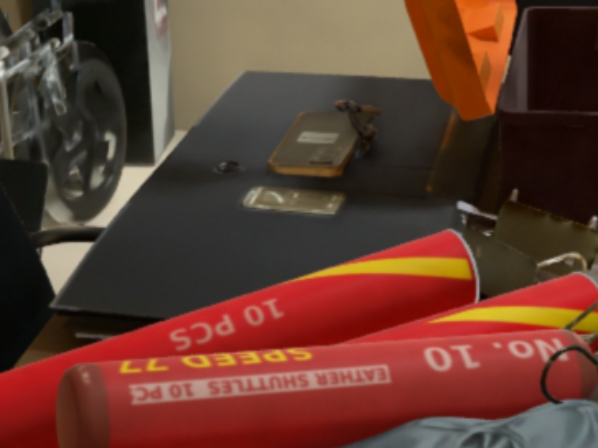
What distance separates the red tube seen at (236, 425) from the camera (metres)? No need to be exact. Answer: 0.9 m
What's the range from the camera to point (564, 175) (metres)? No need to be exact. Answer: 1.4 m
Determine whether point (96, 257) or point (4, 114) is closer to the camera. Answer: point (96, 257)
